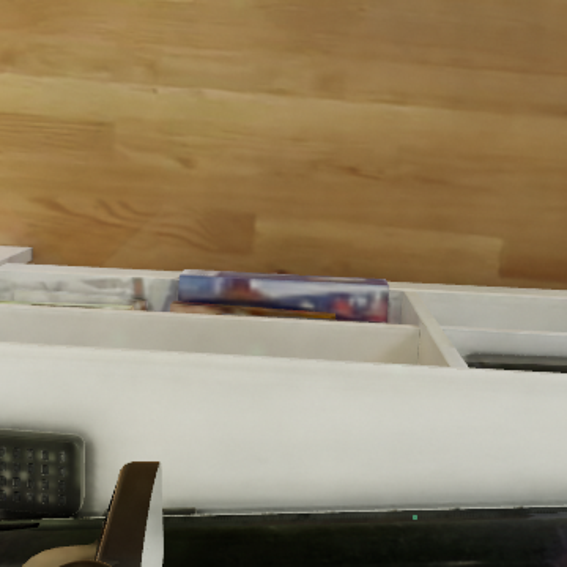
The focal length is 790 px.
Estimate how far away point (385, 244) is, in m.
1.138
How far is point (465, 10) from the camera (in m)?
1.070
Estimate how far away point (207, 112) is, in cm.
112.5
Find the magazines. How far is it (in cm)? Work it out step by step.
Position in the image: (96, 298)
Opposite edges: (14, 293), (147, 305)
Apparent span = √((147 - 14)² + (305 - 293)²) = 134 px
Physical span ≈ 17.5 cm
Distance from the camera = focal length × physical span / apparent span = 790 × 17.5 / 134 = 103.2 cm
